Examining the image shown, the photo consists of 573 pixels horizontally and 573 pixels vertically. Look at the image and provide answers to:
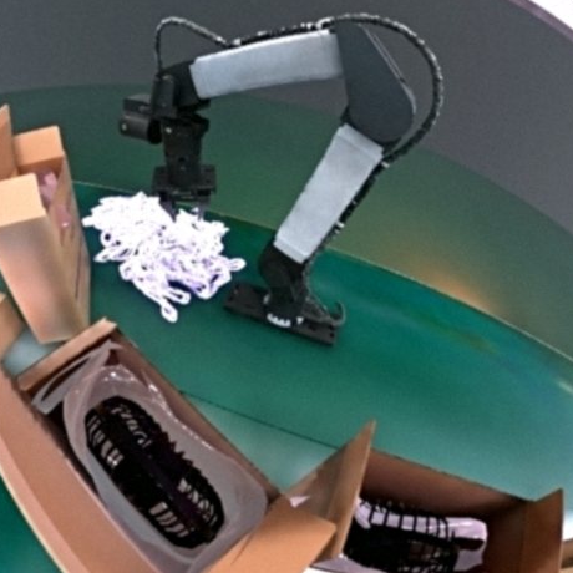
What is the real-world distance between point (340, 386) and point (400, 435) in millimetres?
125

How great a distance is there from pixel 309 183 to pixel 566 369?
0.879m

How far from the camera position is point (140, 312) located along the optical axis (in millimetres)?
519

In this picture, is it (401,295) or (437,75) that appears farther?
(401,295)

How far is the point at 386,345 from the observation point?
58.6cm

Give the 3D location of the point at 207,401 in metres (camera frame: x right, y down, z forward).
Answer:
(-0.109, 0.161, 0.437)

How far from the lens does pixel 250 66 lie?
12.55 inches

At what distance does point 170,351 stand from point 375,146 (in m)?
0.397

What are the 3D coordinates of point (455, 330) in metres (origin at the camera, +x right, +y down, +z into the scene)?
(0.371, 0.083, 0.665)

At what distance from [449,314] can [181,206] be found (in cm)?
67.0

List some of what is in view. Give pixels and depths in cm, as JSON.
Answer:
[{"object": "brown box", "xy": [45, 257], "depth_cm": 33.7}, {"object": "clear bag", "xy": [143, 462], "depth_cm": 18.6}]

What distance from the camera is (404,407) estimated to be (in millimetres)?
500

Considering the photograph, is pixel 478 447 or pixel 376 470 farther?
pixel 478 447

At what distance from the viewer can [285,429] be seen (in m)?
0.433

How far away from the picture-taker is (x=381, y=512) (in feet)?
0.789

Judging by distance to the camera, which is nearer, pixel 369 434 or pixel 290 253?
pixel 369 434

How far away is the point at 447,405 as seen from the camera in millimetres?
522

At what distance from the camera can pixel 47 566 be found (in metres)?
0.217
